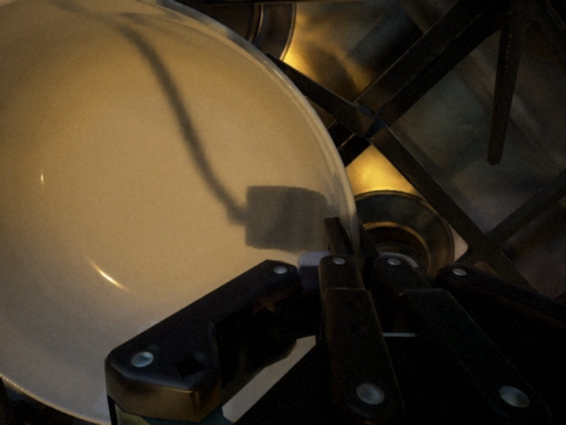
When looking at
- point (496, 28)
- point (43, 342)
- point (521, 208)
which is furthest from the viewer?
point (521, 208)

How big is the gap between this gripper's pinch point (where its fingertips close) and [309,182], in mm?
38

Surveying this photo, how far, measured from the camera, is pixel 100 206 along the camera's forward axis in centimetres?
21.8

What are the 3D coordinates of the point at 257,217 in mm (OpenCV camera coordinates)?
(-13, 3, 213)

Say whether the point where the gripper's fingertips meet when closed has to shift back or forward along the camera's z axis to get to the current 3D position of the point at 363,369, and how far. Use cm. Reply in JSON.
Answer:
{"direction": "back", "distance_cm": 9.6}

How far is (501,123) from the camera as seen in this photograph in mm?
232

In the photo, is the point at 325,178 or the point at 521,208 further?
the point at 521,208

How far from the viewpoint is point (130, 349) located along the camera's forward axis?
0.09 metres

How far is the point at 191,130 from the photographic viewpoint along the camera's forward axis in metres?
0.20

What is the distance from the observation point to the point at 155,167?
8.16 inches

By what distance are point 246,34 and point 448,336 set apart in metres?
0.22

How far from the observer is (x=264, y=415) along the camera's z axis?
0.08m

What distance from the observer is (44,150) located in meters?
0.20

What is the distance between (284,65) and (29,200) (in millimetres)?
151

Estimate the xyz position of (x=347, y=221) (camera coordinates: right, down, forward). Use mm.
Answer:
(23, 3, 149)

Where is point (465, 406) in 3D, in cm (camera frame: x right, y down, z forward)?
(3.5, 3.7, 7.8)

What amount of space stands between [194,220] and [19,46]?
0.10 metres

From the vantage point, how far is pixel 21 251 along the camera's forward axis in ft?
0.68

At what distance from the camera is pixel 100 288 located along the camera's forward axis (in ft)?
0.75

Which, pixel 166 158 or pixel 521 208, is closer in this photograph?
pixel 166 158

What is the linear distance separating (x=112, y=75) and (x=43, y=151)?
5.4cm

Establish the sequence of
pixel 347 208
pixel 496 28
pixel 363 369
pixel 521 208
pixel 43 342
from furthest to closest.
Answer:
pixel 521 208 > pixel 496 28 > pixel 43 342 > pixel 347 208 > pixel 363 369

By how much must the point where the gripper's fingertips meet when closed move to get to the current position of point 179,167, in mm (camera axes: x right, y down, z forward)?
(-76, -34, 34)

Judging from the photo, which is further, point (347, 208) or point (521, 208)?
point (521, 208)

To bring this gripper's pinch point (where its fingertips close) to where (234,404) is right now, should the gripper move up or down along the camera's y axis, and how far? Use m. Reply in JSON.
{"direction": "down", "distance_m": 0.073}

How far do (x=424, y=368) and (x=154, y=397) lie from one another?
0.06m

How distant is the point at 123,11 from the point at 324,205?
0.367 ft
